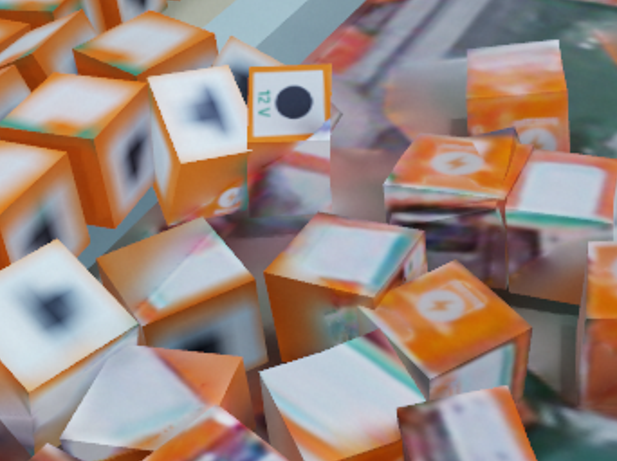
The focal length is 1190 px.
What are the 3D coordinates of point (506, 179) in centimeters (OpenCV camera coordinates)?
(7.7, -2.0, 46.2)

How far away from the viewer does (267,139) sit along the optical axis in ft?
1.612

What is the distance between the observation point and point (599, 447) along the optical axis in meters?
0.405

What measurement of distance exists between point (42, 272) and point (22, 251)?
4.2cm

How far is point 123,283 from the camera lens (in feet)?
1.439

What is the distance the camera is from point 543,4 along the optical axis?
0.686 meters

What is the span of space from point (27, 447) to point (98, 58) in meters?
0.189

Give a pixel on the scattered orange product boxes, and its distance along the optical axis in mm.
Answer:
[152,386], 389 mm

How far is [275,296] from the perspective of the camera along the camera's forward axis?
0.437m

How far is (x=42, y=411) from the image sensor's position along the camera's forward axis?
0.394 m

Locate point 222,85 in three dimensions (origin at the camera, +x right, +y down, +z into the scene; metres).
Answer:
(-0.037, -0.062, 0.509)

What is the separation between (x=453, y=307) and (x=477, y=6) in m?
0.325

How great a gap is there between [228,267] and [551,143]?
0.174 m

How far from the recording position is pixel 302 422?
372mm

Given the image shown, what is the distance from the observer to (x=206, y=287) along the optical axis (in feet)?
1.418
